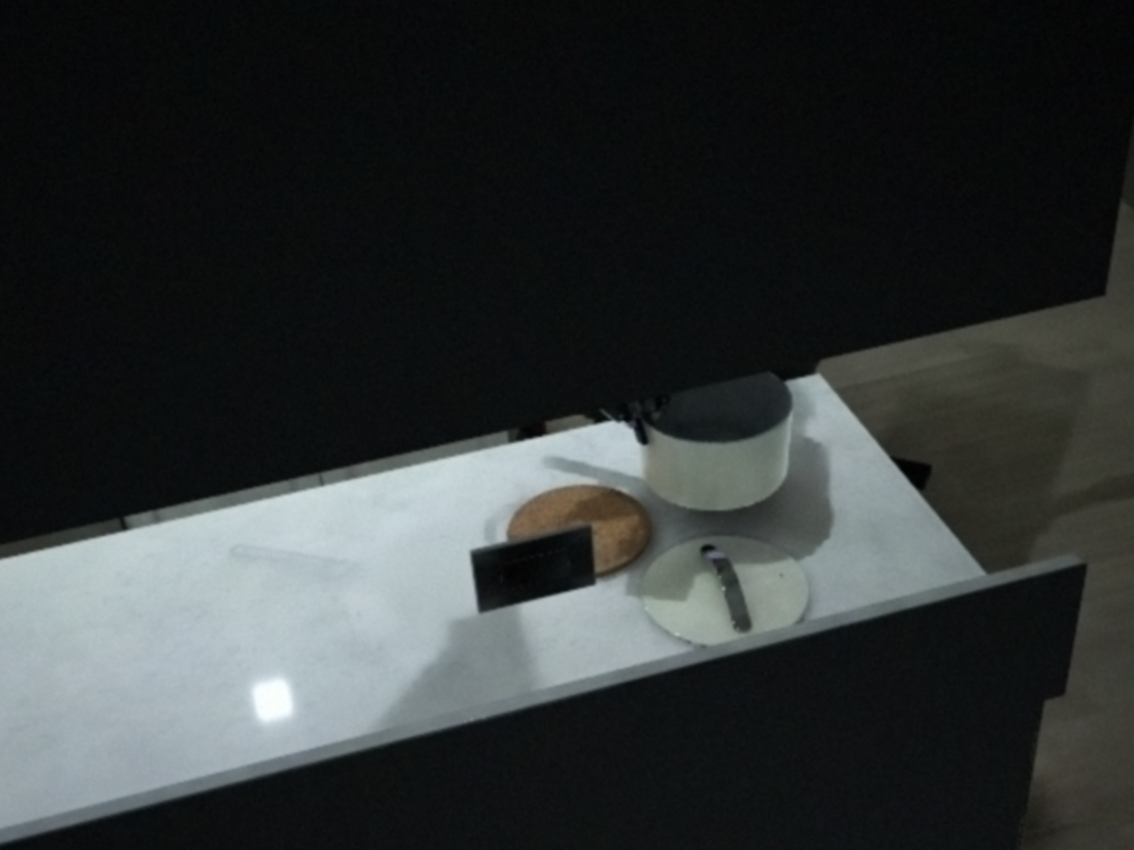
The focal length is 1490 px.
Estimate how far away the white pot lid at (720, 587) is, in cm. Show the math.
Real size ≈ 20.1 cm
Edges: (645, 607), (800, 567)
Apparent size = √((800 − 645)² + (607 − 567)²) = 160 px
Distance = focal length × real size / apparent size = 1490 × 20.1 / 160 = 187.2 cm
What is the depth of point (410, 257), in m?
1.16
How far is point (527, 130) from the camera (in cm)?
112.9
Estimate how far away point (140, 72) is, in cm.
102.8
